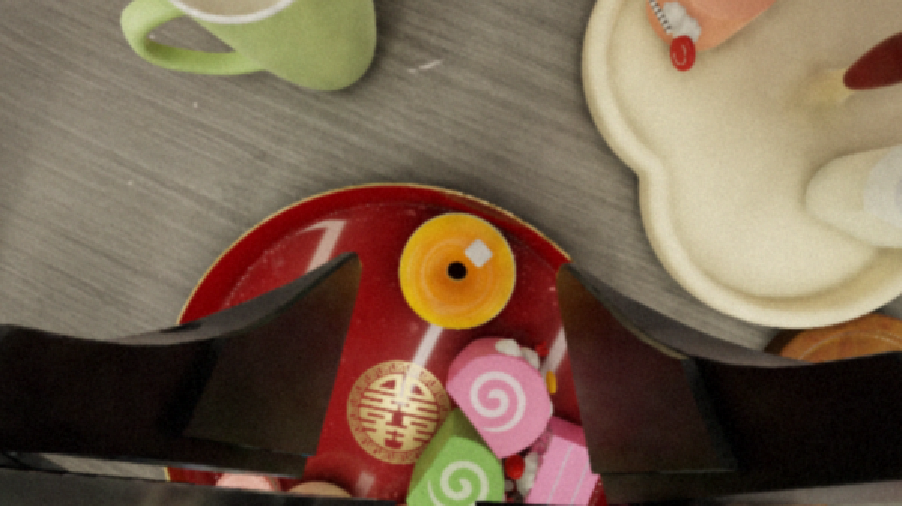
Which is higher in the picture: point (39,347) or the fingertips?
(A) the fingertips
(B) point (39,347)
A
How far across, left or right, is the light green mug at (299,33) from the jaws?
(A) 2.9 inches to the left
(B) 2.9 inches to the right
A
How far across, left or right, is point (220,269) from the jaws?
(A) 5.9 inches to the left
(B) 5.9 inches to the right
A
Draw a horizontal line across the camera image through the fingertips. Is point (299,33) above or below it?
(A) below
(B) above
B
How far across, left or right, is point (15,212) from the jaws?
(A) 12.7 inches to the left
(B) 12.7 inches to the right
A
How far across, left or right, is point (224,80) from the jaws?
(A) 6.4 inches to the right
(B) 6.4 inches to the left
B
